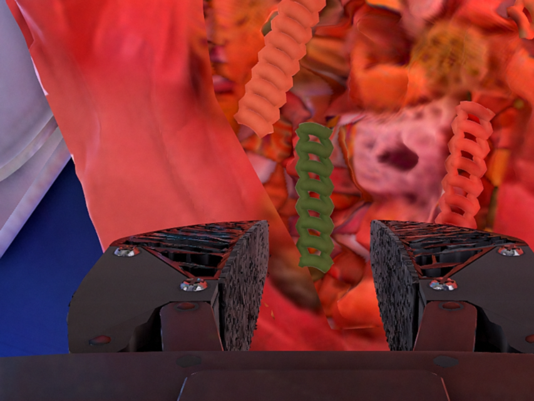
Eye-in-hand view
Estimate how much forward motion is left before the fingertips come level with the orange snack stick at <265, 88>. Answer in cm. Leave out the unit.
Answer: 6.6
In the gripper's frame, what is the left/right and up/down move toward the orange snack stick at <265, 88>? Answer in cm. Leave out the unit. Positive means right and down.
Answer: (-1.9, -3.4)
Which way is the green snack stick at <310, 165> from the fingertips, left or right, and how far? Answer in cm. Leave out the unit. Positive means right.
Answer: -0.3
